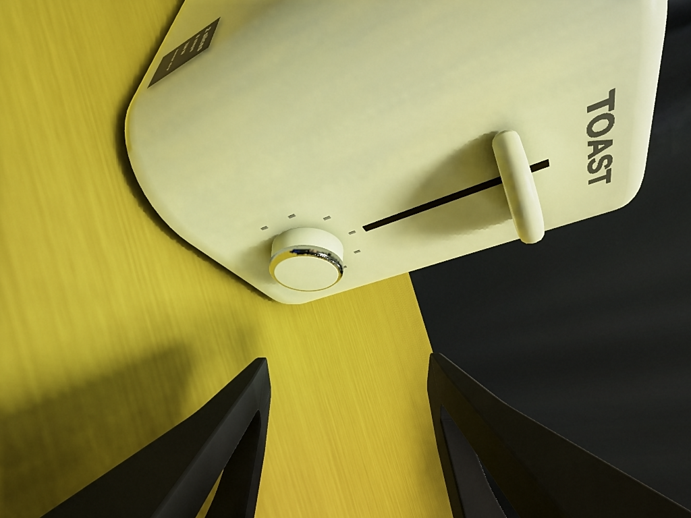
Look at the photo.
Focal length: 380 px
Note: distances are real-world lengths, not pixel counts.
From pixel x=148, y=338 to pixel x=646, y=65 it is 16.2 cm.
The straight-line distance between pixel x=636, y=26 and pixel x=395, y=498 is 28.1 cm.
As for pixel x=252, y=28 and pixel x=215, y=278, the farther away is pixel x=215, y=278.
